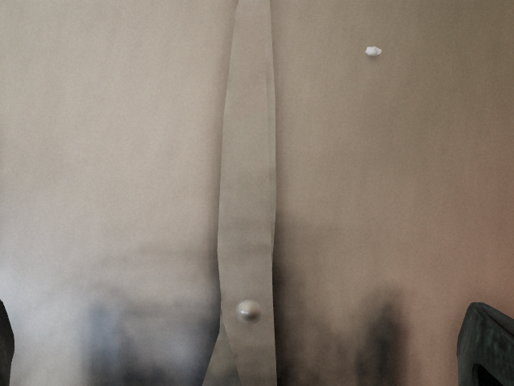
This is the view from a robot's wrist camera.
The approach depth from the fingertips to the scissors at (x=238, y=241) is about 0.032 m.
Along the tool axis, pixel (x=108, y=37) sits beyond the tool tip by 0.075 m.
To be level with pixel (x=304, y=336), the gripper must still advance 0.020 m.
The lateral and vertical move bringing the gripper in line with pixel (x=108, y=37) is 0.039 m to the left and 0.045 m up.
